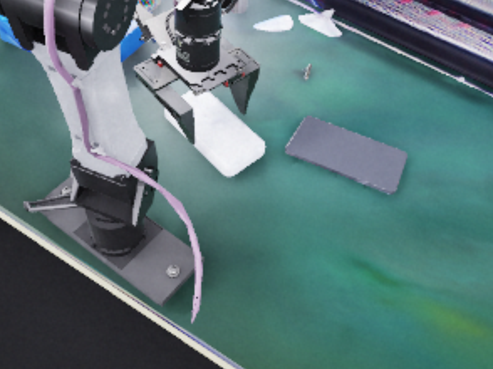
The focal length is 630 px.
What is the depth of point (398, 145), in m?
0.940
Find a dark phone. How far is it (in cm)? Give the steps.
Position in the image: (334, 150)
Opposite edges: (293, 133), (401, 174)
Apparent span = √((401 - 293)² + (174 - 133)²) = 116 px
Real span ≈ 16.6 cm
Depth = focal length · real span / apparent span = 630 · 16.6 / 116 = 90.2 cm
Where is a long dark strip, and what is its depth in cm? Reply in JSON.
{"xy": [347, 0], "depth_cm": 107.3}
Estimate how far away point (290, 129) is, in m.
0.934
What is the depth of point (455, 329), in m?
0.767
